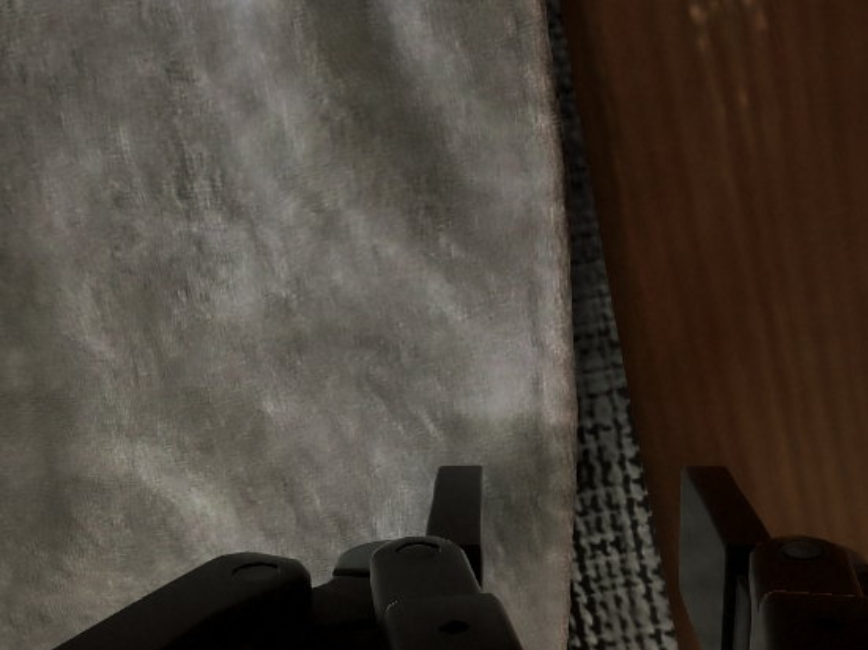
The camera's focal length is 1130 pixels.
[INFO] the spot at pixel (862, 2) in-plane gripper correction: 4.6 centimetres to the right, then 8.2 centimetres up
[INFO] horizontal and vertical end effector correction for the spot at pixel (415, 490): 2.8 centimetres to the left, then 0.2 centimetres up
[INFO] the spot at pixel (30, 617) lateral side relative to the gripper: Left
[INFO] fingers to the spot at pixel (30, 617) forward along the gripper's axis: 0.9 centimetres
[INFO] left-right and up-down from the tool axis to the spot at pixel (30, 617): 9.5 centimetres to the left, then 2.1 centimetres down
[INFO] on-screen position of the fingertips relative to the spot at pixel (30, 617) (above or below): Above
